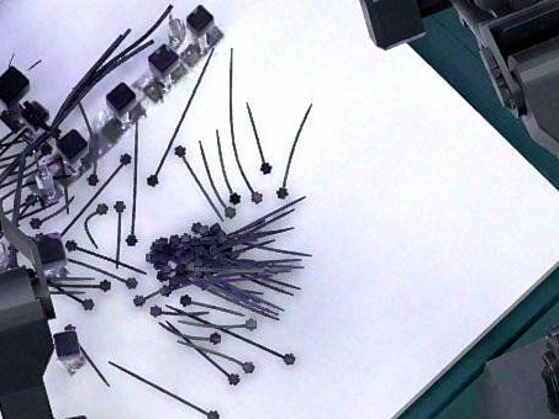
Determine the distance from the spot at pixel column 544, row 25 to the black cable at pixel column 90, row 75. It comes to 0.53 m.
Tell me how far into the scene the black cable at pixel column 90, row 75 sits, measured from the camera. 3.04 m or so.
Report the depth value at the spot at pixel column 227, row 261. Estimated at 3.04 m.
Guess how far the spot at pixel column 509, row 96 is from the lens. It's 2.63 m away.
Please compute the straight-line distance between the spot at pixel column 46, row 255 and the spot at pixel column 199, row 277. It comes to 0.14 m.
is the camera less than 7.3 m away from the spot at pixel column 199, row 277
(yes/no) yes
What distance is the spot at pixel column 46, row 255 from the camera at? It's 2.99 m away.
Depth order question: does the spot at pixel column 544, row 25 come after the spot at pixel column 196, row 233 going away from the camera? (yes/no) no
